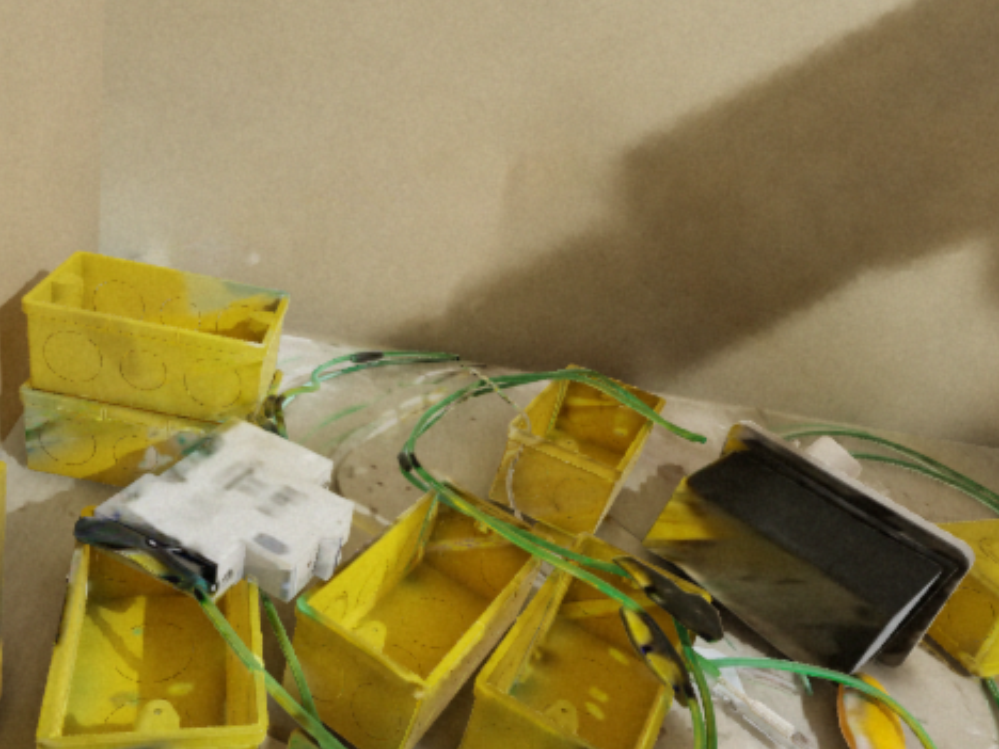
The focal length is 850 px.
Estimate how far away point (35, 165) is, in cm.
38.9
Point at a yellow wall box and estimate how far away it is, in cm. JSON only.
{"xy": [353, 673], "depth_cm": 28.3}
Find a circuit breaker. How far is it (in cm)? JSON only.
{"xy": [212, 519], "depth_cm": 29.2}
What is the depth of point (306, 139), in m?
0.502
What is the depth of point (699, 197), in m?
0.528
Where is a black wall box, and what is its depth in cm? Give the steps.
Pixel: (863, 549)
Opposite edges: (750, 627), (861, 482)
Size in the image = √((861 − 750)² + (627 − 482)²) = 183 px
Real size ≈ 8.1 cm
Depth = focal length × real size ÷ size in the image = 850 × 8.1 ÷ 183 = 37.6 cm
